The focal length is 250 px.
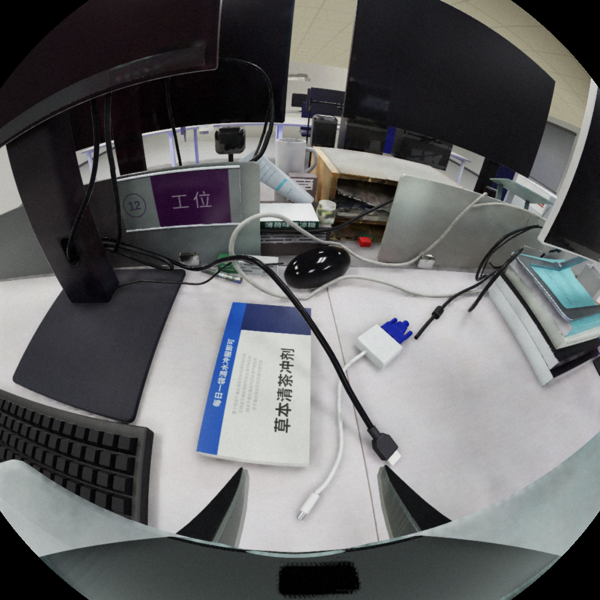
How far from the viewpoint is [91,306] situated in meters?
0.293

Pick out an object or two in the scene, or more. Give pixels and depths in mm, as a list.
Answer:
- black book [533, 326]: 287 mm
- black mouse [310, 266]: 344 mm
- black cable [387, 452]: 198 mm
- white box [260, 365]: 248 mm
- white cable [303, 513]: 159 mm

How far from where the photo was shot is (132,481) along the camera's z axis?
0.147 metres

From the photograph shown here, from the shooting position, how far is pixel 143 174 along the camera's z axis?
26.5 cm

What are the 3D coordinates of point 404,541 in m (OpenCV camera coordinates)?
(0.006, 0.015, 0.010)

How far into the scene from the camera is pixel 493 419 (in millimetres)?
227

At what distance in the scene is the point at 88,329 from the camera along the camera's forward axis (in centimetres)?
26.5

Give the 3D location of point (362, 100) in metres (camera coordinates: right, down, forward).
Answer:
(0.122, -0.385, 0.371)

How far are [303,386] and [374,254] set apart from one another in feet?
0.992

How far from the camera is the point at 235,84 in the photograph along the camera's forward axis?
36.0cm

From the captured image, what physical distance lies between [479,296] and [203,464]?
400 mm

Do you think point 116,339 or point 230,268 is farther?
point 230,268

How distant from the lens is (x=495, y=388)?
25.8 centimetres

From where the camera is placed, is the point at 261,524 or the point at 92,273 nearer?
the point at 261,524

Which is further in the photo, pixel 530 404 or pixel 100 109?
pixel 100 109

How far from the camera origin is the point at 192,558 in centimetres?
0.9

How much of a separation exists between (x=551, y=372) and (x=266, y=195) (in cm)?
71.2
